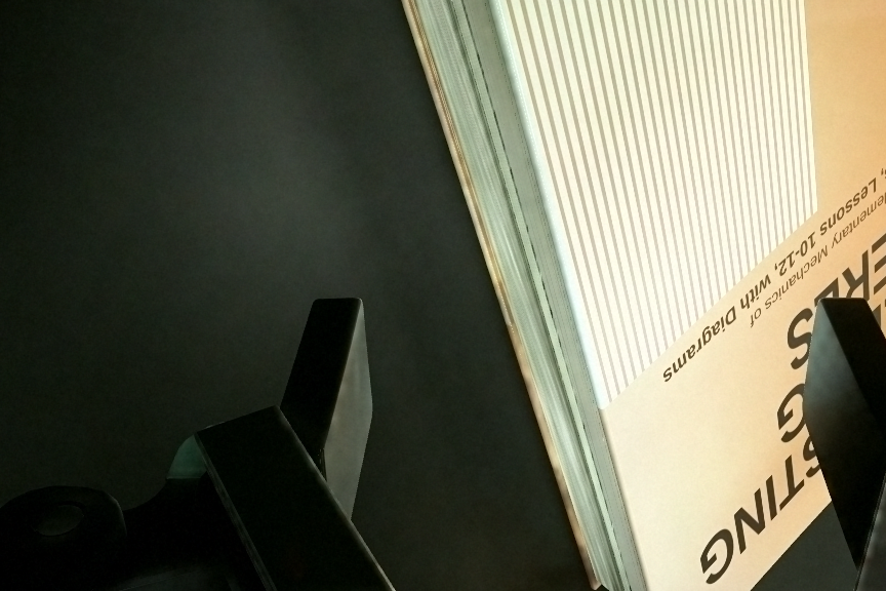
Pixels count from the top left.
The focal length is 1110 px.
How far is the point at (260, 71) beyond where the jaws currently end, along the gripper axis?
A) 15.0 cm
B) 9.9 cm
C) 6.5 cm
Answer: C)
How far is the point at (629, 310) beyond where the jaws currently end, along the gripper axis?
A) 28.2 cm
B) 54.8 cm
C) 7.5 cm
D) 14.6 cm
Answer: C)
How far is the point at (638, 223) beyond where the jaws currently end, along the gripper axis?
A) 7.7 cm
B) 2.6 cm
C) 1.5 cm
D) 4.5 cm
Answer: A)
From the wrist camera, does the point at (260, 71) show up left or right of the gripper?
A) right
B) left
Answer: B)
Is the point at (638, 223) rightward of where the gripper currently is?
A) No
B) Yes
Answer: B)
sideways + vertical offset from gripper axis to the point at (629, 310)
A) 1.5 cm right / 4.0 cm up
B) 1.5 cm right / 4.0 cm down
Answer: B)
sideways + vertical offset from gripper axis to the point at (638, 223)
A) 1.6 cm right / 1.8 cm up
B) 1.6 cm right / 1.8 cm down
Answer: B)
